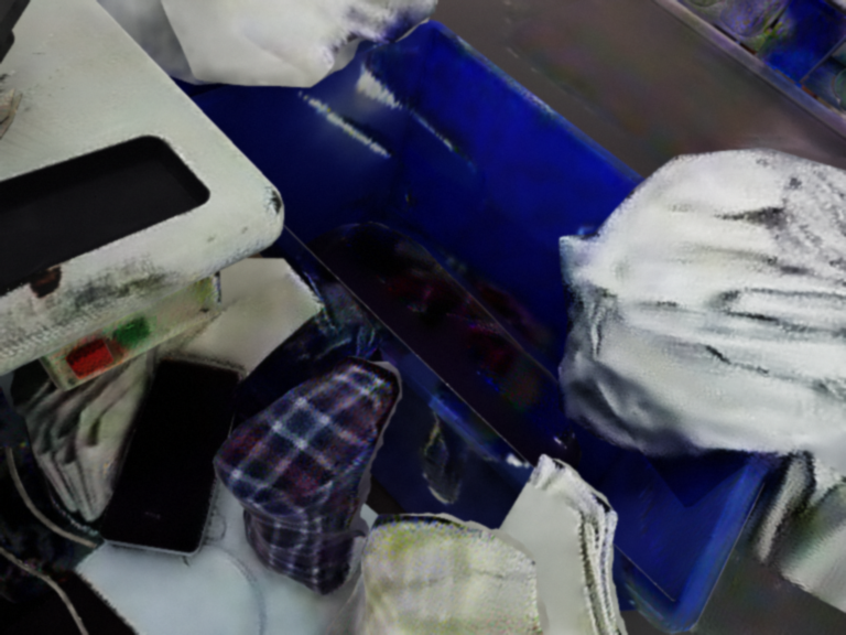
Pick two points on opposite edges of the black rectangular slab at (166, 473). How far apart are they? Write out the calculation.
Physical span ≈ 16.4 cm
Edges: (146, 550), (196, 361)
Span in pixels = √((196 − 146)² + (550 − 361)²) = 196 px
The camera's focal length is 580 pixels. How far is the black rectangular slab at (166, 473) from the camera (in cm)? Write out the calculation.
Distance = focal length × physical span / span in pixels = 580 × 16.4 / 196 = 48.5 cm
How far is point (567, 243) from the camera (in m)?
0.81
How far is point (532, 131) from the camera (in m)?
1.03
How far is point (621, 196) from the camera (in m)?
0.97
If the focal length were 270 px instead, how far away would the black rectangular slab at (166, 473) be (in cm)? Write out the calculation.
Distance = focal length × physical span / span in pixels = 270 × 16.4 / 196 = 22.6 cm
